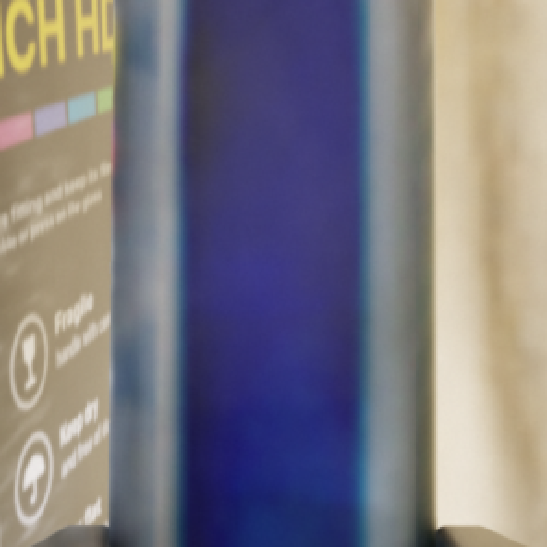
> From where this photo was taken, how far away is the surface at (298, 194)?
about 105 millimetres
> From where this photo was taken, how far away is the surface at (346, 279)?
about 105 millimetres
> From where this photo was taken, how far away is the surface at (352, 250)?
about 105 millimetres
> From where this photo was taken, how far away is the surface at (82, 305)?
about 151 millimetres
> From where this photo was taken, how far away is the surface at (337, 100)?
about 106 millimetres
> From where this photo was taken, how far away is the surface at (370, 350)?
about 105 millimetres
